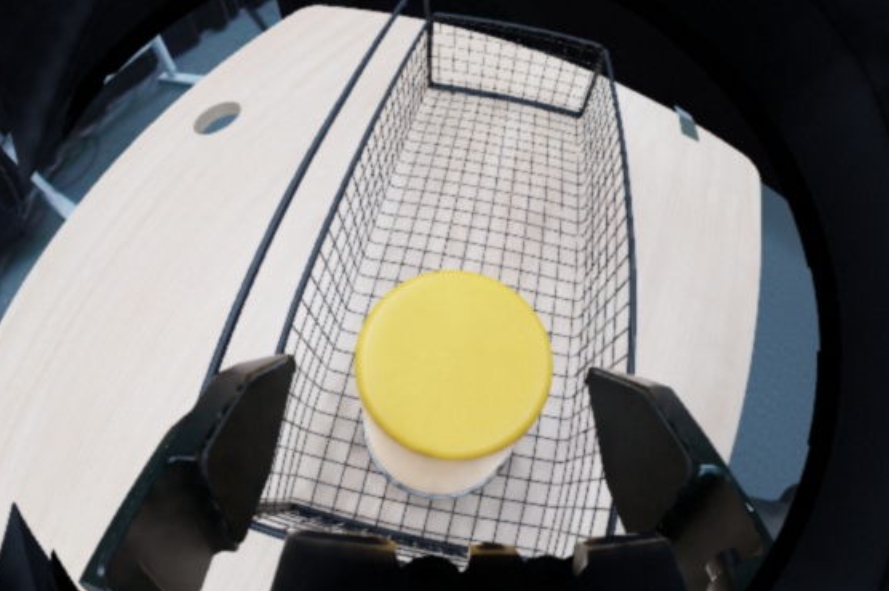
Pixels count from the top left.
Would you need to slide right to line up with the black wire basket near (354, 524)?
no
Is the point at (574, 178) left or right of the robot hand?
My answer: right.
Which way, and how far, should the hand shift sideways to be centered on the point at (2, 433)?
From here, 14.6 inches left.
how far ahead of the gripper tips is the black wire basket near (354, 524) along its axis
Around 1.5 inches to go.
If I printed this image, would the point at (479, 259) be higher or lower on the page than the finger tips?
In the image, the point at (479, 259) appears higher than the finger tips.
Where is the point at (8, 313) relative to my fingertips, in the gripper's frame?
Go 16.3 inches left, 1.6 inches down and 5.4 inches forward.
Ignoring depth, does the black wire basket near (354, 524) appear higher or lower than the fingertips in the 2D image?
In the 2D image, the black wire basket near (354, 524) appears lower than the fingertips.
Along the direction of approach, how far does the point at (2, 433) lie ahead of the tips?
Roughly 2.0 inches.
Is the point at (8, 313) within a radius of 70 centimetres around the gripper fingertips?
yes
